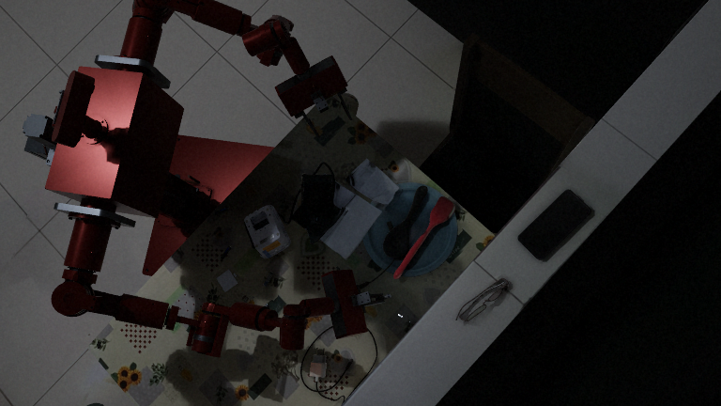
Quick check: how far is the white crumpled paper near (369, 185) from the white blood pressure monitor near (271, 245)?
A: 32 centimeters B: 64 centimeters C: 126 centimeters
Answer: A: 32 centimeters
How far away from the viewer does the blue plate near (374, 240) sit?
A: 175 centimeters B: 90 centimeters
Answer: A: 175 centimeters
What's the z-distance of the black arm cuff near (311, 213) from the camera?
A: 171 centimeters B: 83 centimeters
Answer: A: 171 centimeters
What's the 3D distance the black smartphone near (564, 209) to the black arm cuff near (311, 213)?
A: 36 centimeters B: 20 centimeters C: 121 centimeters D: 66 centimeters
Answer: D: 66 centimeters
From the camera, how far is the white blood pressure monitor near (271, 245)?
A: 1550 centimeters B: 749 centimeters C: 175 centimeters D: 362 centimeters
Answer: C: 175 centimeters
